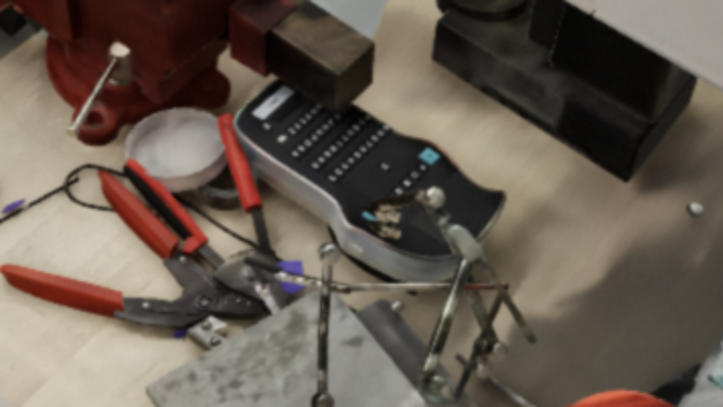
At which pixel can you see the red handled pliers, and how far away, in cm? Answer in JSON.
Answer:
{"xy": [136, 310], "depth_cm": 84.4}

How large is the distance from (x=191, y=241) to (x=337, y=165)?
119 millimetres

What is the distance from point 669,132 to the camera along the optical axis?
40.68 inches

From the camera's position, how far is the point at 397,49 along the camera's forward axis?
104.2 cm

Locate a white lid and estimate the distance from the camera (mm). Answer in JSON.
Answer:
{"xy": [175, 144], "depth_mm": 935}

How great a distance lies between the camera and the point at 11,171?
90.7 centimetres

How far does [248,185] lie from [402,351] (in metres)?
0.165

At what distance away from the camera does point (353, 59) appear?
0.895m

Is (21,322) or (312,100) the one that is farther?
(312,100)

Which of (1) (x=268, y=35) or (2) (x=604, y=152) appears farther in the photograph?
(2) (x=604, y=152)

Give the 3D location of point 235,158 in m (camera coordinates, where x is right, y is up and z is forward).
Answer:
(-0.092, 0.033, 0.903)

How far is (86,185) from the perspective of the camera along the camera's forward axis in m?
0.910

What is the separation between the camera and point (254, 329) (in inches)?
32.52

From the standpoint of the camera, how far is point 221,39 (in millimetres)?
937

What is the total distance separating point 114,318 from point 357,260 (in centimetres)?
18.0

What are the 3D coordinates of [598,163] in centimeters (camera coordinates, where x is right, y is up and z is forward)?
(19.1, 3.3, 99.7)

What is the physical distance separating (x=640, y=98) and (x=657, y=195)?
0.296 ft

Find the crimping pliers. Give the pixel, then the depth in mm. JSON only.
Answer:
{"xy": [225, 276], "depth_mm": 862}

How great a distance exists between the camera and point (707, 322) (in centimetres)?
92.5

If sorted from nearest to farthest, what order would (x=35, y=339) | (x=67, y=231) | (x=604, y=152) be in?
(x=35, y=339) → (x=67, y=231) → (x=604, y=152)
